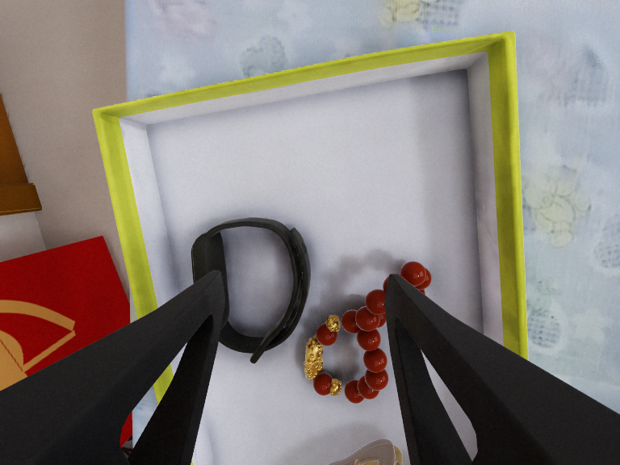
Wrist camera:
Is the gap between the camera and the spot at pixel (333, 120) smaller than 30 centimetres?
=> yes
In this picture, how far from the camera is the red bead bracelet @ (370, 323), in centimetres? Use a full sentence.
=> Looking through the camera, the red bead bracelet @ (370, 323) is about 13.9 centimetres away.
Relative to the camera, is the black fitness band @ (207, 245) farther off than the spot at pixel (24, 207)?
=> no
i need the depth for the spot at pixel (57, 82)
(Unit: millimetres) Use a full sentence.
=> Along the camera's viewing axis, the spot at pixel (57, 82) is 701 millimetres out.
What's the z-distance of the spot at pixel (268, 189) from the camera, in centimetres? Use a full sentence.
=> The spot at pixel (268, 189) sits 16.2 centimetres from the camera.
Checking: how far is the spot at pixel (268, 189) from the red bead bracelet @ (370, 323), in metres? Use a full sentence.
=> The Euclidean distance from the spot at pixel (268, 189) to the red bead bracelet @ (370, 323) measures 0.078 metres.
